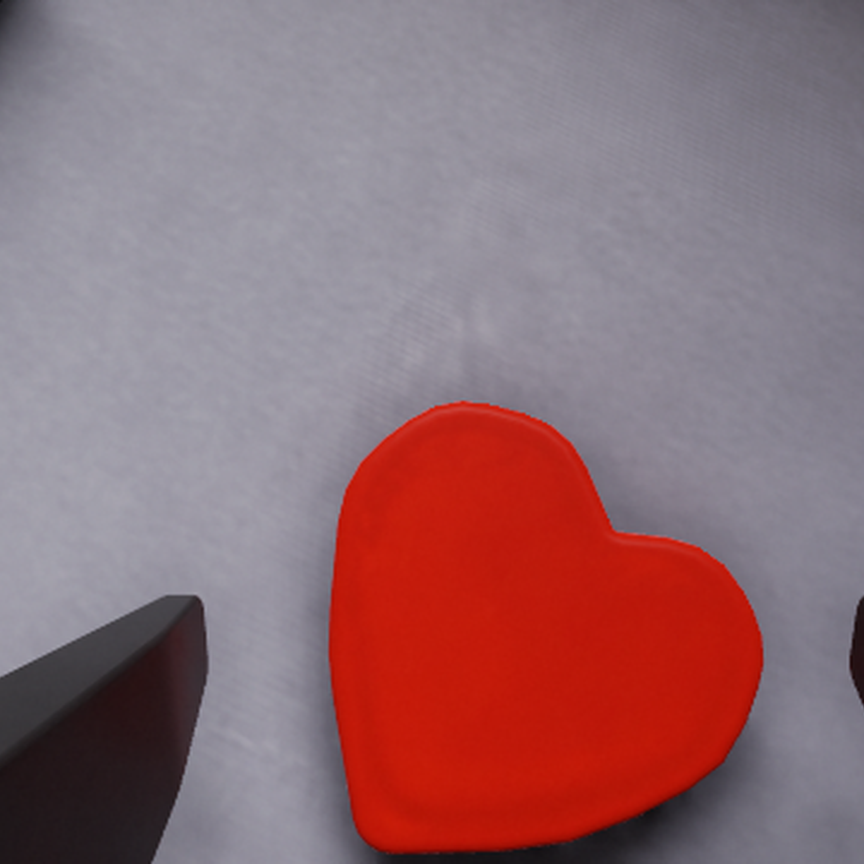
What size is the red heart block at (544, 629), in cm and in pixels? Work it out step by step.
Physical size ~ 5.2 cm
Endpoints: (537, 417), (552, 844)
Size in the image = sqrt((552 - 537)**2 + (844 - 417)**2) = 427 px
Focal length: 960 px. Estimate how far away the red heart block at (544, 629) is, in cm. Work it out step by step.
Depth = focal length * physical size / size in the image = 960 * 5.2 / 427 = 11.7 cm
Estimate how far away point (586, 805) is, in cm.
11.5
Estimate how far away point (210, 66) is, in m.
0.151
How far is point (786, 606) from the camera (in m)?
0.135
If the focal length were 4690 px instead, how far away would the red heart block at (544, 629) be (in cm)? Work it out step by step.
Depth = focal length * physical size / size in the image = 4690 * 5.2 / 427 = 57.1 cm
